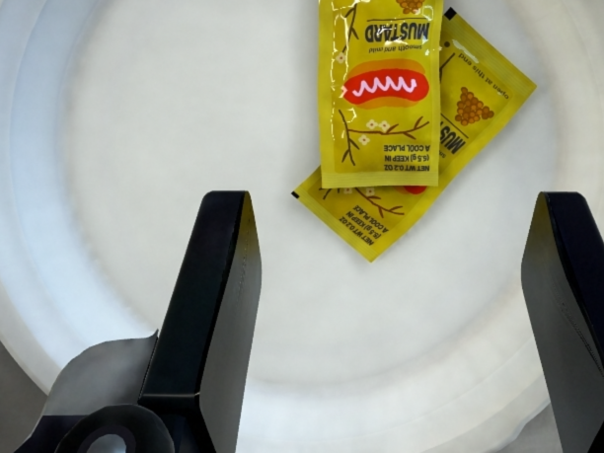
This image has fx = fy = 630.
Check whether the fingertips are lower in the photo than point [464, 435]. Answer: no
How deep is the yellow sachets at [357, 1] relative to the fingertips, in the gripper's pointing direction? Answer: approximately 10.5 centimeters
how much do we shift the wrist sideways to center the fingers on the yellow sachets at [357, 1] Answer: 0.6 centimeters to the left
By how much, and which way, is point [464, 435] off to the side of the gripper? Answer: 2.8 centimeters to the right
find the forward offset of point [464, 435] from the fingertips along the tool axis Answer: approximately 2.5 centimeters
